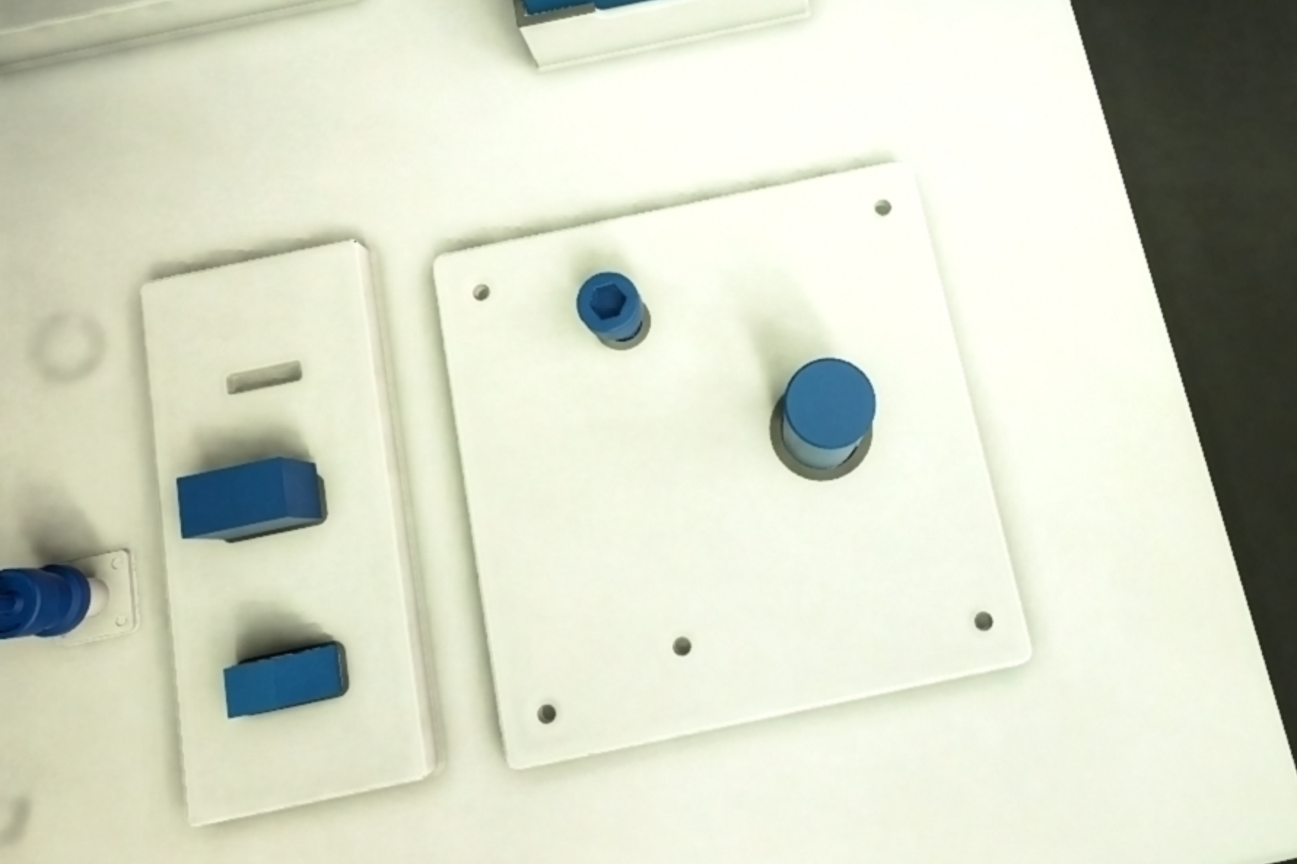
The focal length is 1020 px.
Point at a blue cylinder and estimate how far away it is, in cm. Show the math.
Pixel: (820, 397)
Endpoints: (783, 413), (875, 413)
Apparent size = 875 - 783 = 92 px
Actual size ≈ 1.6 cm
Depth = focal length × actual size / apparent size = 1020 × 1.6 / 92 = 17.7 cm
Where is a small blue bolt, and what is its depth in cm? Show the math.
Pixel: (600, 305)
Endpoints: (589, 329), (634, 284)
Apparent size = √((634 - 589)² + (329 - 284)²) = 64 px
Actual size ≈ 1.3 cm
Depth = focal length × actual size / apparent size = 1020 × 1.3 / 64 = 20.7 cm
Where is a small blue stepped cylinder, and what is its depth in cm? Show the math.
Pixel: (40, 602)
Endpoints: (45, 566), (45, 637)
Apparent size = 637 - 566 = 71 px
Actual size ≈ 1.4 cm
Depth = focal length × actual size / apparent size = 1020 × 1.4 / 71 = 20.1 cm
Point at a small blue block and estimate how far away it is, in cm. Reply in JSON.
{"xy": [269, 691], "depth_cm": 19.5}
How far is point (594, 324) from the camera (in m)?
0.205
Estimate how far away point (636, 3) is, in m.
0.230
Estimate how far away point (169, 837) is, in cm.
21.4
